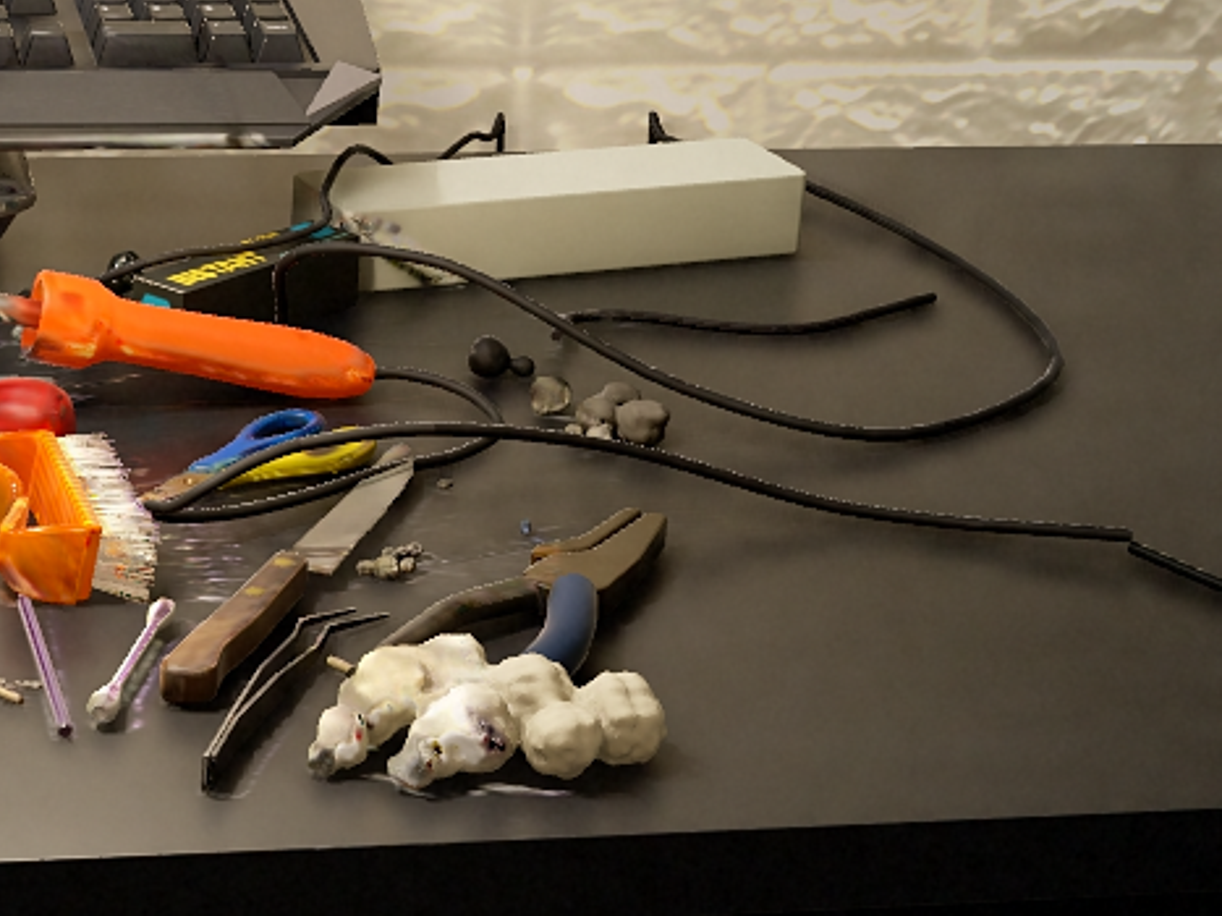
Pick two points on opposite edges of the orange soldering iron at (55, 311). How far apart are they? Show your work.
Physical size ~ 3.0 cm
Endpoints: (45, 363), (63, 272)
Apparent size = sqrt((63 - 45)**2 + (363 - 272)**2) = 93 px
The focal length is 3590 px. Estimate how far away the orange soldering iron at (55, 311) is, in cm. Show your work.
Distance = focal length * physical size / apparent size = 3590 * 3.0 / 93 = 115.8 cm
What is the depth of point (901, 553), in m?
1.085
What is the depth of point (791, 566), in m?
1.072
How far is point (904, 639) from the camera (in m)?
1.025
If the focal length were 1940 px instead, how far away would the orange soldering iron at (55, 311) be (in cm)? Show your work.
Distance = focal length * physical size / apparent size = 1940 * 3.0 / 93 = 62.6 cm
